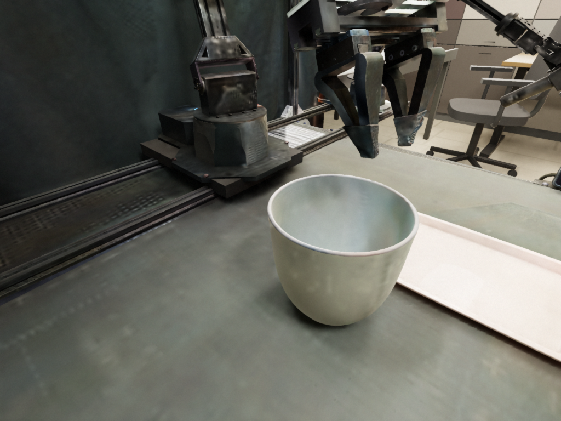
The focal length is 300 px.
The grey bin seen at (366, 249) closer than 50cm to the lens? Yes.
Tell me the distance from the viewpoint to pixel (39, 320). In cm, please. Measured from the camera, pixel (39, 320) is 28.9cm away.
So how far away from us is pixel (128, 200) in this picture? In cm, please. In camera coordinates, pixel (128, 200) has a depth of 48.0cm.
